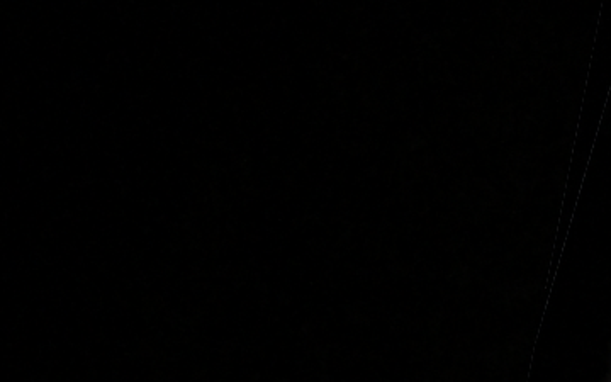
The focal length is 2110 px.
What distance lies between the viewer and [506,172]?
178.6cm

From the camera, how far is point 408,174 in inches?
70.14

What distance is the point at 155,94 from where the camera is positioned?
181.3 centimetres

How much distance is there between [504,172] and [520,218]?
0.151ft

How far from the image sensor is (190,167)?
5.829 feet

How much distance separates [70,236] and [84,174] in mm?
61

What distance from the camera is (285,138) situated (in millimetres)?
1795

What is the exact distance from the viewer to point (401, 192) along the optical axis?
69.76 inches

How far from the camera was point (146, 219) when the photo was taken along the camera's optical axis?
1749 mm

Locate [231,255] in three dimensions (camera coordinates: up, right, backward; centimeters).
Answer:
(-5.3, -6.1, -173.4)

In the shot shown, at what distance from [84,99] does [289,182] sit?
0.631 feet

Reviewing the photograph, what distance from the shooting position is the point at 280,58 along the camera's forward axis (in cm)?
183.7

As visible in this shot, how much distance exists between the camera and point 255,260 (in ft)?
5.685

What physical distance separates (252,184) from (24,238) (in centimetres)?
19.4

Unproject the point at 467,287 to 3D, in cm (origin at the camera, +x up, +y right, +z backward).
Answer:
(-7.9, 13.3, -172.7)

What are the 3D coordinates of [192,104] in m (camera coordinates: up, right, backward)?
(0.074, -0.096, -1.809)
